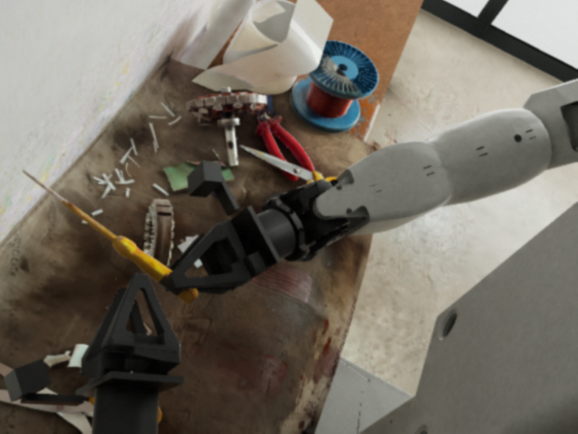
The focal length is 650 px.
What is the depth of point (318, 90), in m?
1.09
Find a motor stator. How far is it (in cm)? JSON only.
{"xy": [201, 105], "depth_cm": 96.0}
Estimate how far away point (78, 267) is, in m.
0.85
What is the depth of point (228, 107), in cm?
95.9
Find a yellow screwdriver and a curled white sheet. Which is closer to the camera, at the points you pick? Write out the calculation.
Yellow screwdriver: at (129, 252), depth ≈ 64.0 cm
Curled white sheet: at (296, 44), depth ≈ 103.2 cm
Depths: 64.0 < 103.2
Closer to the camera: yellow screwdriver
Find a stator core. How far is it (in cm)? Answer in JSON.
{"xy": [160, 248], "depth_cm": 81.0}
